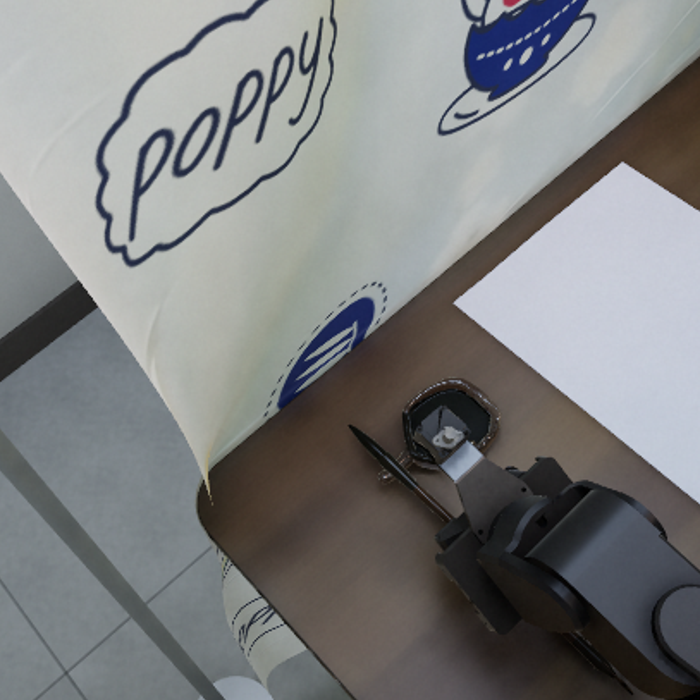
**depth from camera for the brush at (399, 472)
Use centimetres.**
81.6 centimeters

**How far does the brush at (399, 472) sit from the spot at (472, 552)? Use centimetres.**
13.5 centimeters

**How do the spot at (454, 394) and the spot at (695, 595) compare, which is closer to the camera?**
The spot at (695, 595)

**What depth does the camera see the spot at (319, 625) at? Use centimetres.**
79.0 centimeters

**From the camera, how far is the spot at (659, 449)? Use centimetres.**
83.0 centimeters

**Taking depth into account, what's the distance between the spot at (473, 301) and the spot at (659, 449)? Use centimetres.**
19.1 centimeters

